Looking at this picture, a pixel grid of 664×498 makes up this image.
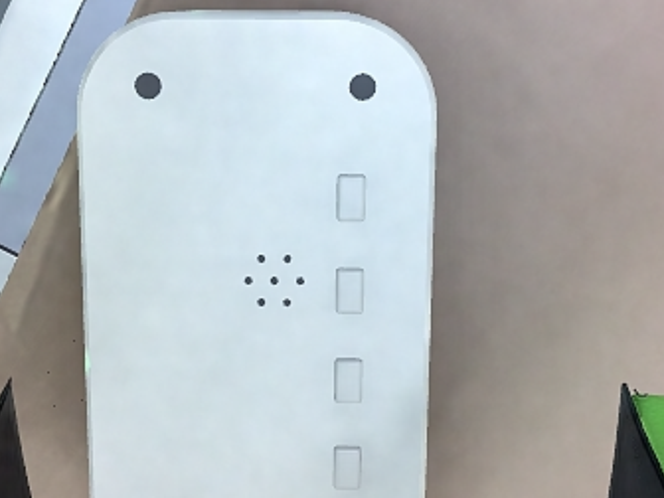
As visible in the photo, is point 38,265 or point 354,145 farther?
point 38,265

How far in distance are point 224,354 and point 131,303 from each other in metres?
0.023

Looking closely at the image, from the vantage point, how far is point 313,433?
0.235 m

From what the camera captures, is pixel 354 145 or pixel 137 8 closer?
pixel 354 145

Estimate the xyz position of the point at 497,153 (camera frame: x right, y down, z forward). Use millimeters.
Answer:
(41, -24, 267)

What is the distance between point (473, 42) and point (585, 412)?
0.329ft

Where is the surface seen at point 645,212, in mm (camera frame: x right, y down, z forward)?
(78, -9, 271)

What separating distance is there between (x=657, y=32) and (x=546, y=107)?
32 millimetres

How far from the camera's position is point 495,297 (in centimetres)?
27.6

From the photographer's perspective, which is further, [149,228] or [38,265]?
[38,265]

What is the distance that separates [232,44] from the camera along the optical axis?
0.707ft

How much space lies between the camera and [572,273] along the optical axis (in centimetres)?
27.5

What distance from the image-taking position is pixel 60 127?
40.9 centimetres

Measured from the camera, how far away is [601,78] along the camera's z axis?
0.865 feet

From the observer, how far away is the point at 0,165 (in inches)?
16.19

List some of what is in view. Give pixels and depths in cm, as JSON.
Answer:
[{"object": "small white clock", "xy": [208, 441], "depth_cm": 23.5}]

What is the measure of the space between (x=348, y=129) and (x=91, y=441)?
89 mm

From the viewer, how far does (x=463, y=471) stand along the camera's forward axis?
286mm
